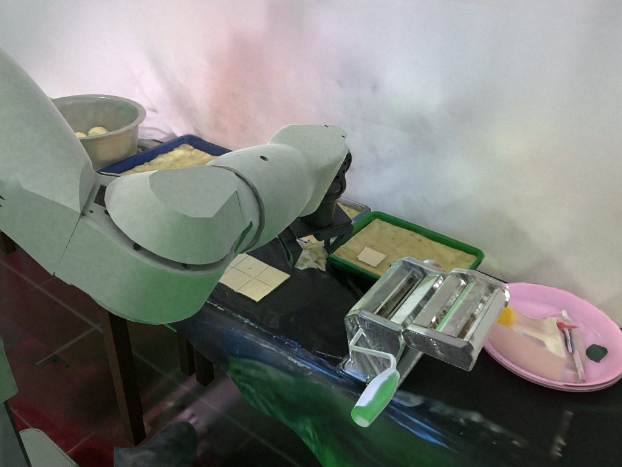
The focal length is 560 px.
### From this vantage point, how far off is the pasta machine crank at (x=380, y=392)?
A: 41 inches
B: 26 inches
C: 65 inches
B

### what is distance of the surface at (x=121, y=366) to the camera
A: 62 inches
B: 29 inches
A

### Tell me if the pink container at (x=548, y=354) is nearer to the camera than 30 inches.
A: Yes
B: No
B

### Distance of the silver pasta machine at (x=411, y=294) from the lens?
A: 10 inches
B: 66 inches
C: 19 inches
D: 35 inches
D

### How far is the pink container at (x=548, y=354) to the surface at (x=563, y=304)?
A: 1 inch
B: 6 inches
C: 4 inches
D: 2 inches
B

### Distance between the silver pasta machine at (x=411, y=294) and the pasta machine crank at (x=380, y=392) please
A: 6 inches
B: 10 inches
B

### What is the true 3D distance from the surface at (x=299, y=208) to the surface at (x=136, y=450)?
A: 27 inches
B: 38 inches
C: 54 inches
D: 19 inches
C

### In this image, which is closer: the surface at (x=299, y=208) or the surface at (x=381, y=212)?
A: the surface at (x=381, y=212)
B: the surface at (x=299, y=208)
B

